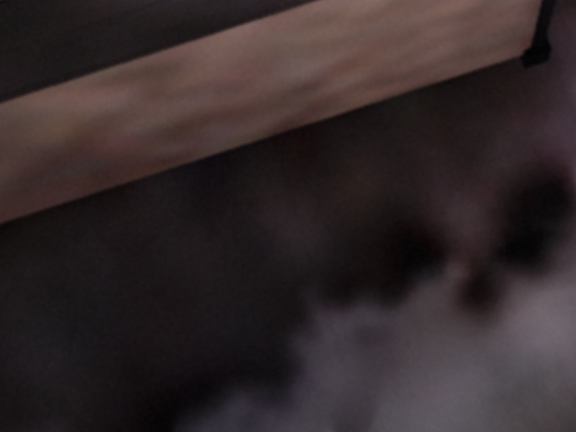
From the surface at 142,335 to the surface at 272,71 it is 61cm.
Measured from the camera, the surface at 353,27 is 205cm away.
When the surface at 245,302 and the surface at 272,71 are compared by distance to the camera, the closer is the surface at 272,71.
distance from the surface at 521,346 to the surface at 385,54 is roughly 58cm
